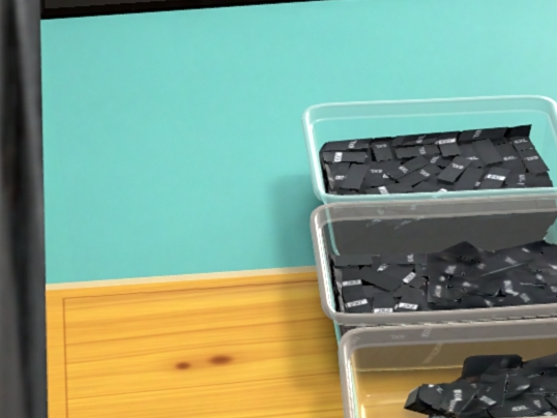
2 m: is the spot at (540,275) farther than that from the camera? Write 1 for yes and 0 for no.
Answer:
0
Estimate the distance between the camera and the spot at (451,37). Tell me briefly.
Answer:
Maybe 1.70 m.
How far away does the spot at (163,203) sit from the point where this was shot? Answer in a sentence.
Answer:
Its depth is about 1.52 m.
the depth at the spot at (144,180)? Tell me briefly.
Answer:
Depth: 1.54 m.
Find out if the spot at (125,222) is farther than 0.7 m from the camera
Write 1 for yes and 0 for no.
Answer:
1
